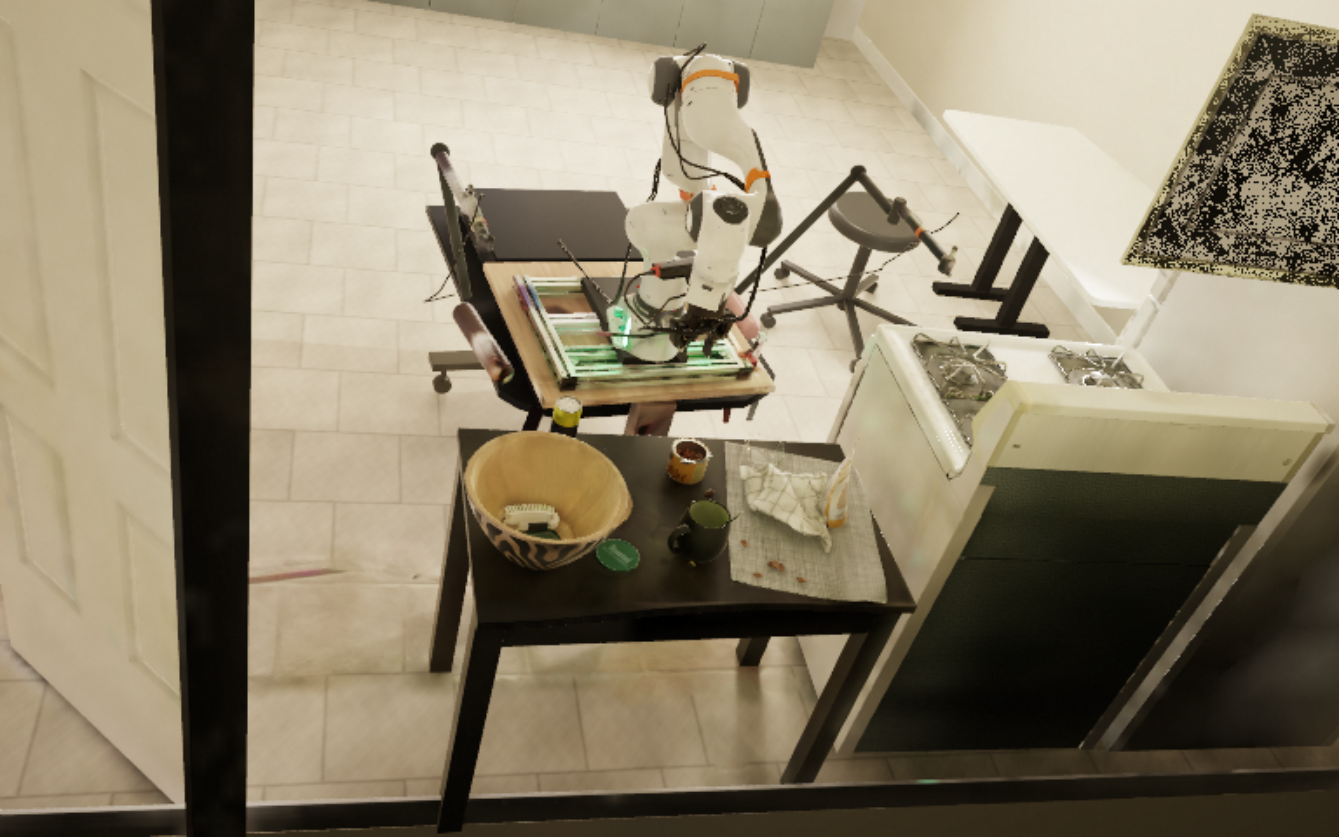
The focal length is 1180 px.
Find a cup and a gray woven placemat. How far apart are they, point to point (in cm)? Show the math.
Cup: pixel (698, 518), depth ~ 240.7 cm
Gray woven placemat: pixel (855, 567), depth ~ 246.5 cm
Gap in the image plane ~ 34.7 cm
Depth gap = 246.5 - 240.7 = 5.8 cm
Straight-line distance = sqrt(gap in the image plane**2 + depth gap**2) = sqrt(34.7**2 + 5.8**2) = 35.2 cm
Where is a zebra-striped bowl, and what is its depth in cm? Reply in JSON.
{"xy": [536, 469], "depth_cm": 235.9}
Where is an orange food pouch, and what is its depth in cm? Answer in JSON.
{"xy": [837, 494], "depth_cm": 250.1}
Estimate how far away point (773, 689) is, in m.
3.142
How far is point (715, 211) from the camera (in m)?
2.125
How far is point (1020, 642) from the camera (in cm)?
283.4
